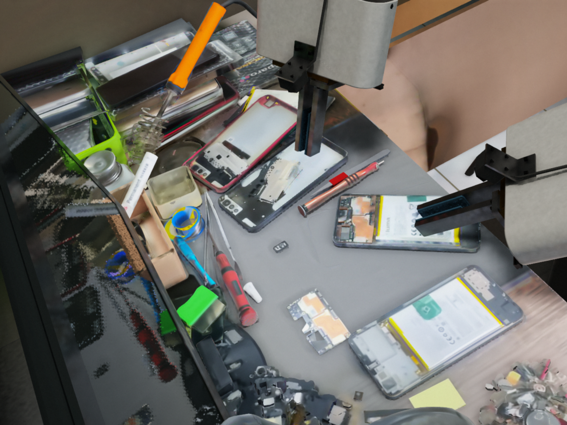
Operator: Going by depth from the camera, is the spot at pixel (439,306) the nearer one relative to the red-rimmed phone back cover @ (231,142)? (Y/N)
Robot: Y
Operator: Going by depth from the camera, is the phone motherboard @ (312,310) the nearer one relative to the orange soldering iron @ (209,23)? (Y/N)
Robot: Y
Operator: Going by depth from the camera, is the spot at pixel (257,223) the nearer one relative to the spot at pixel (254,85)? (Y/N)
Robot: Y
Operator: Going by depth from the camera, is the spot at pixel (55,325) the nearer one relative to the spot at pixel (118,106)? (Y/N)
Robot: Y
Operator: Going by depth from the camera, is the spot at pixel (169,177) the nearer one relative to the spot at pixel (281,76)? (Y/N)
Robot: N
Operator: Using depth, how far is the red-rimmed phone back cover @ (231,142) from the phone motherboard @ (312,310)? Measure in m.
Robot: 0.28
